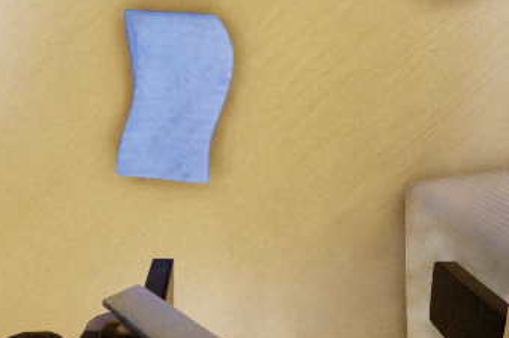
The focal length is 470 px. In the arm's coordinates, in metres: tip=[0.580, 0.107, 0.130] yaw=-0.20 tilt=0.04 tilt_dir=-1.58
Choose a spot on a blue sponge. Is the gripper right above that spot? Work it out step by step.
Blue sponge: at (180, 60)
Going straight down, the gripper lands at: (254, 157)
Offset right in the image ≈ -0.051 m
Offset up in the image ≈ 0.066 m
Image right, in the arm's axes = (cos(yaw), sin(yaw)) = (cos(-0.20), sin(-0.20)) = (0.980, -0.199)
Image up, in the arm's axes = (-sin(yaw), cos(yaw)) = (0.199, 0.980)
Move = offset right * image right + offset up * image up = -0.051 * (0.980, -0.199) + 0.066 * (0.199, 0.980) = (-0.037, 0.075) m
New position = tip + move = (0.580, 0.107) + (-0.037, 0.075) = (0.543, 0.182) m
Distance to move = sqrt((-0.037)^2 + 0.075^2) = 0.084 m
Lined up (within 0.02 m)? 0.084 >= 0.02, so no
